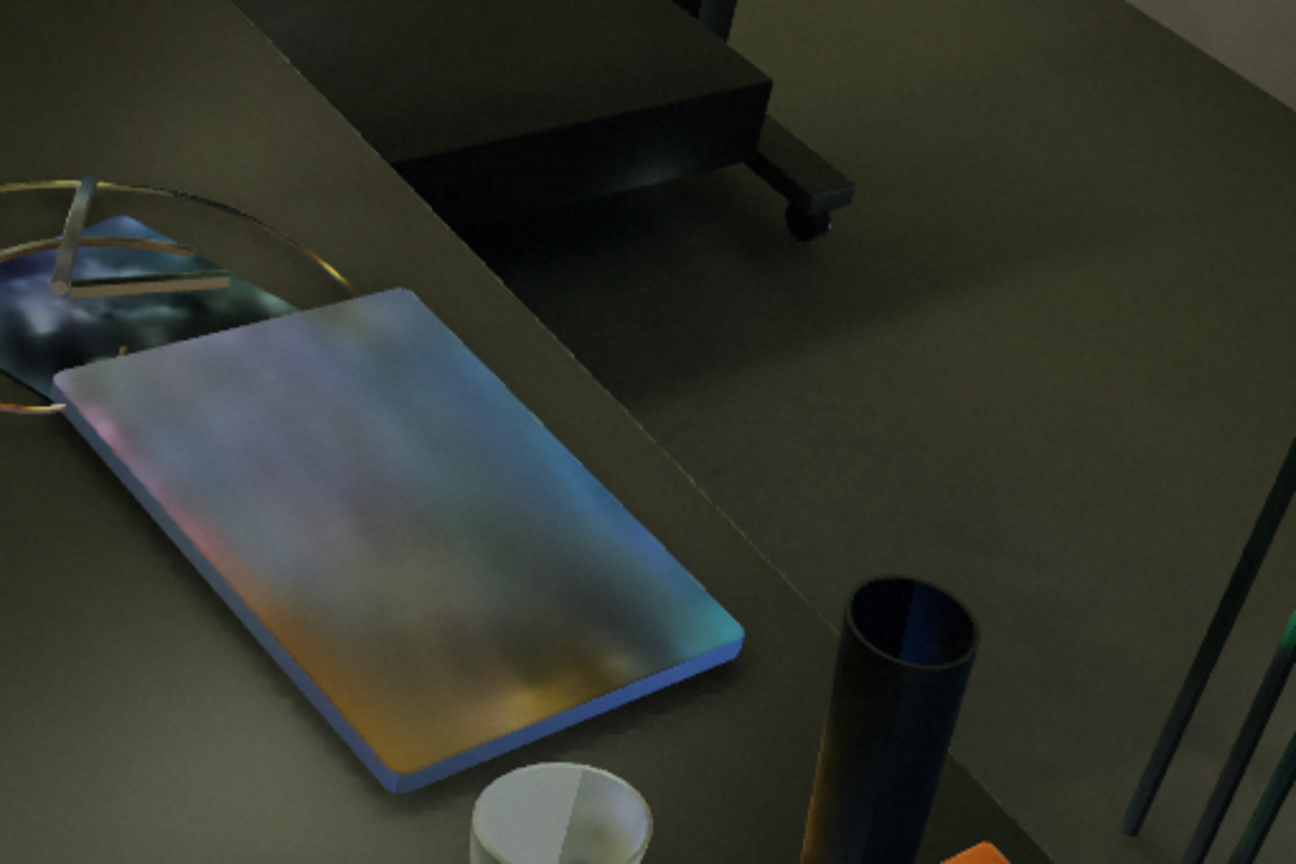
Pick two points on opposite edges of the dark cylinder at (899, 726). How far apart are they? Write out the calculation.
True size ≈ 4.7 cm
Edges: (826, 714), (952, 736)
Apparent size = √((952 - 826)² + (736 - 714)²) = 128 px
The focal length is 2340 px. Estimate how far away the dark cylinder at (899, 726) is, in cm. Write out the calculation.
Depth = focal length × true size / apparent size = 2340 × 4.7 / 128 = 85.9 cm
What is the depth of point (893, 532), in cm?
237.1
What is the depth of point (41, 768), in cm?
98.5
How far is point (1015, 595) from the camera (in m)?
2.317
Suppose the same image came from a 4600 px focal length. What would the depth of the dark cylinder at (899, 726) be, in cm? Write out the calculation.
Depth = focal length × true size / apparent size = 4600 × 4.7 / 128 = 168.9 cm
